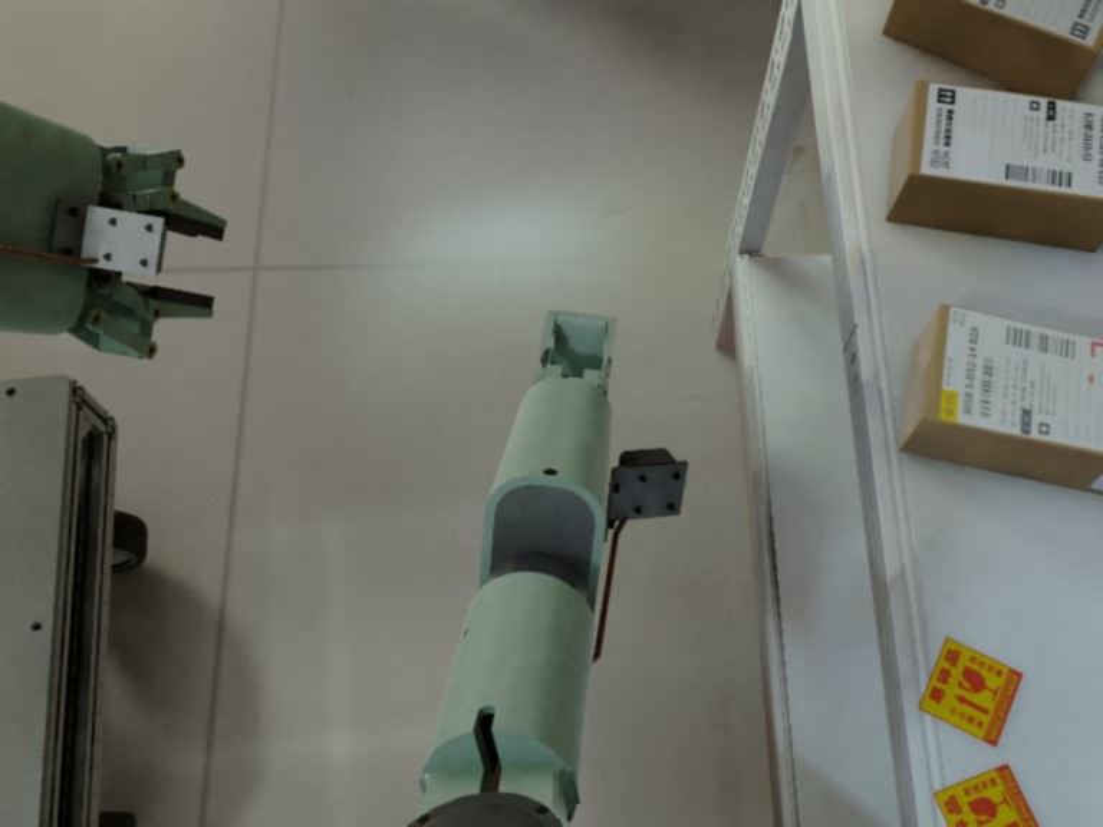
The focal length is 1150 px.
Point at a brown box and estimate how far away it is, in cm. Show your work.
Pixel: (1014, 173)
Edge pixels: (990, 238), (1011, 92)
Size in the image = √((1011 - 990)² + (238 - 92)²) = 148 px
True size ≈ 9.8 cm
Depth = focal length · true size / size in the image = 1150 · 9.8 / 148 = 76.1 cm
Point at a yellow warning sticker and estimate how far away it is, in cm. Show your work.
Pixel: (980, 704)
Edge pixels: (932, 673), (1009, 710)
Size in the image = √((1009 - 932)² + (710 - 673)²) = 85 px
True size ≈ 4.8 cm
Depth = focal length · true size / size in the image = 1150 · 4.8 / 85 = 64.9 cm
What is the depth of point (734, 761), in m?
1.387
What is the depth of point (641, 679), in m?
1.427
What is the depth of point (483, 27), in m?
1.820
